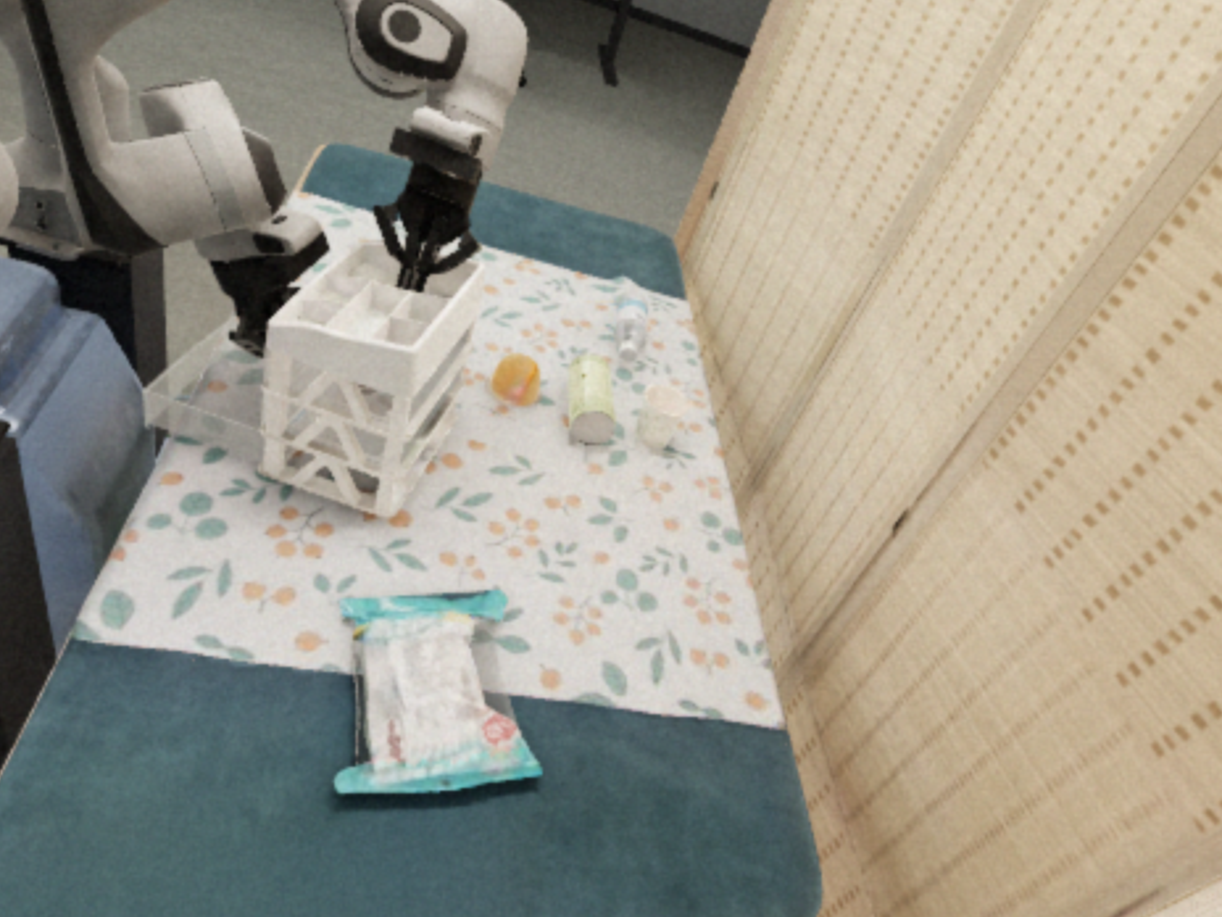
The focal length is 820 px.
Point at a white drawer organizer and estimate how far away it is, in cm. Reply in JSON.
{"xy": [359, 383], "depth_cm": 84.9}
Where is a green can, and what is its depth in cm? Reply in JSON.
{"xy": [588, 399], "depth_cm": 117.0}
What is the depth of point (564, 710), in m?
0.865
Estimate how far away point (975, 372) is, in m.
1.062
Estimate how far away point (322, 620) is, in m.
0.841
